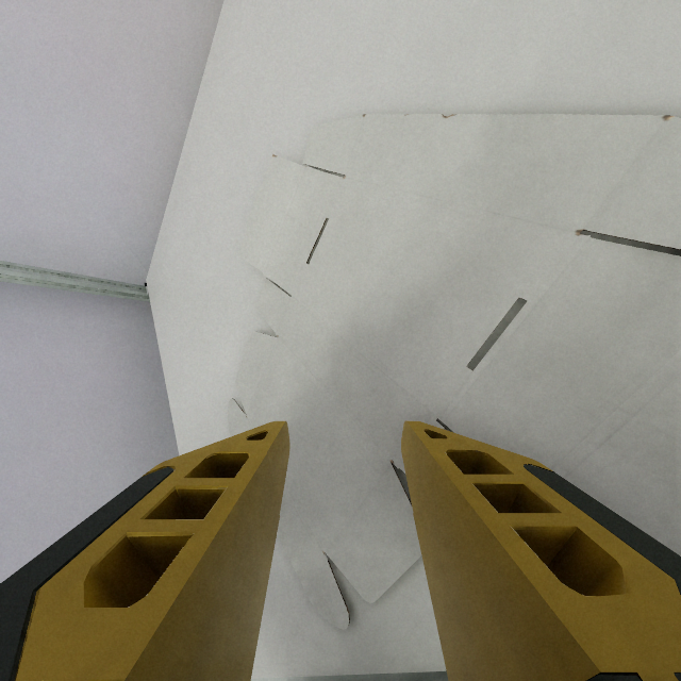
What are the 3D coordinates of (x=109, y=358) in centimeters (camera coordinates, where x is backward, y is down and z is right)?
(-48.2, 3.6, -47.6)

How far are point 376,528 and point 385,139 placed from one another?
24.2 cm

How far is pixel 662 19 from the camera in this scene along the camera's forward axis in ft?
0.274

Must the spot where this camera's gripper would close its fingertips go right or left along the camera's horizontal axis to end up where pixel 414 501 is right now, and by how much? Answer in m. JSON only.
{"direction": "right", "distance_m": 0.021}

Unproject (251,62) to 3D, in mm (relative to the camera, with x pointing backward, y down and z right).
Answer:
(-279, -331, -106)

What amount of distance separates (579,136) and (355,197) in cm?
11.3

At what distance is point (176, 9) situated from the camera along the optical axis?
354 mm

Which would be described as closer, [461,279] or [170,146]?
[461,279]

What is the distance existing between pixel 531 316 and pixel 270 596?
0.300 meters

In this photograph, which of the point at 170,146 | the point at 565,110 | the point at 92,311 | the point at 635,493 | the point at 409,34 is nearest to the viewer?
the point at 635,493

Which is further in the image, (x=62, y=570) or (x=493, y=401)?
(x=493, y=401)

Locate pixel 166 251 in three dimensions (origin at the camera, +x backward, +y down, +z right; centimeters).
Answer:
(-47.3, -17.9, -35.1)

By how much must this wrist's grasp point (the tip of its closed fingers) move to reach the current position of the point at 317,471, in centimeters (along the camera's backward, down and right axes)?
(-8.9, 6.4, -1.9)

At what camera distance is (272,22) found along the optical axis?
0.253 meters

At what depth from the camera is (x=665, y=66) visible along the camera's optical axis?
8.3 centimetres

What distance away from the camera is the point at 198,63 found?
401mm

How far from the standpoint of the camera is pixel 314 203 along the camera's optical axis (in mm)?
190

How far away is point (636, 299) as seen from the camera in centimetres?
8.2

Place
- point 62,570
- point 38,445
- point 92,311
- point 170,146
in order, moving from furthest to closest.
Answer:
point 92,311, point 170,146, point 38,445, point 62,570

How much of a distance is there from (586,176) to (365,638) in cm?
27.0

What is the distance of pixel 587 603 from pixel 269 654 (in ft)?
1.041

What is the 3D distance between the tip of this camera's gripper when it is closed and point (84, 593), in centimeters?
6.6

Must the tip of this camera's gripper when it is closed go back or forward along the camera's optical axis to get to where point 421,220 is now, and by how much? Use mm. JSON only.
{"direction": "forward", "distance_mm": 48}

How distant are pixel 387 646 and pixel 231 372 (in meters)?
0.252

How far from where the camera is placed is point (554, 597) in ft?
0.096

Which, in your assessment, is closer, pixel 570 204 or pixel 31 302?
pixel 570 204

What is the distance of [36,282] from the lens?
0.488 meters
